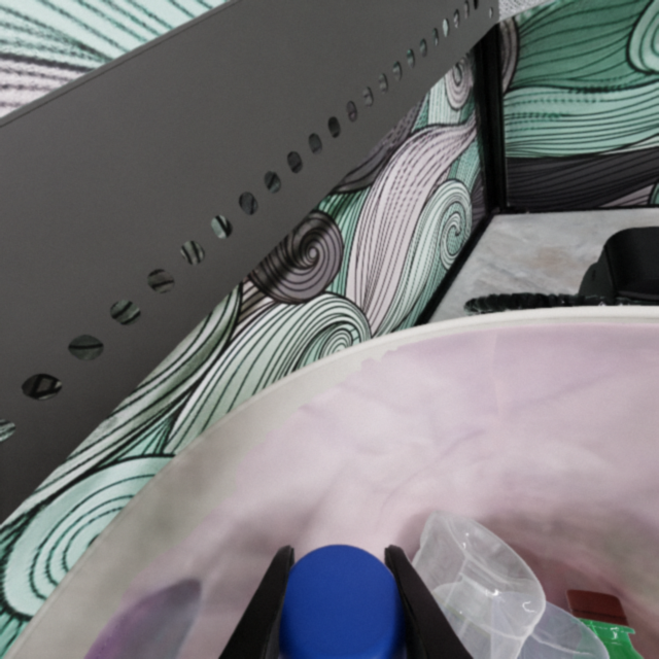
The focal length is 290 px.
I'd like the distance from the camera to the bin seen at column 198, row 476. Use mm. 104 mm
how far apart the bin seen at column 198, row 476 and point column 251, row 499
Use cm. 3.0 cm
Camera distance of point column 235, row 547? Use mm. 124 mm
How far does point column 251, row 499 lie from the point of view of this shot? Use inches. 4.8 in
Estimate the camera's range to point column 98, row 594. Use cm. 9.2 cm
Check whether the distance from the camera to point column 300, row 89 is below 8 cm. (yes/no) no
